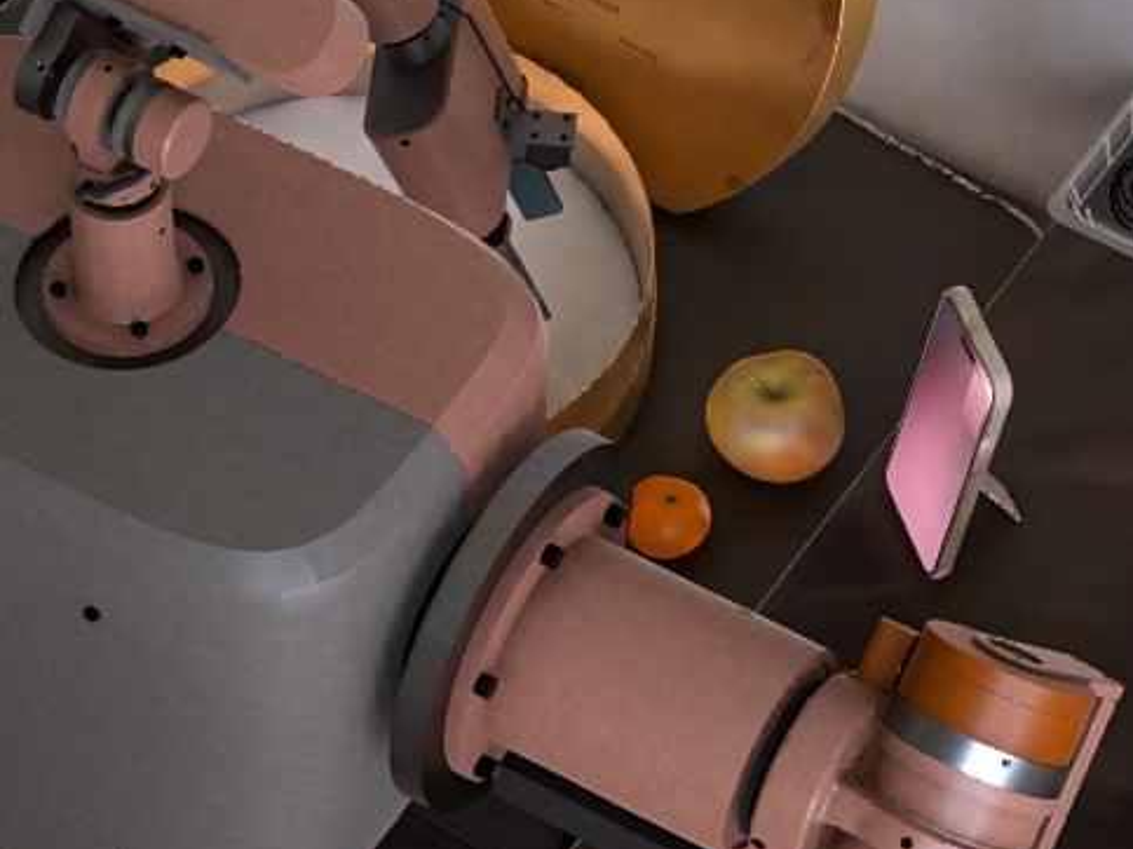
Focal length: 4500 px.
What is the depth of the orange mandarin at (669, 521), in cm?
250.0
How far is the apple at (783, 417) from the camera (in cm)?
252.9
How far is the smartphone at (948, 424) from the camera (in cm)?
243.4
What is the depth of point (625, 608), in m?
1.800
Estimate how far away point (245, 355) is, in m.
1.804
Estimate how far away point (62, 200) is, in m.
1.853
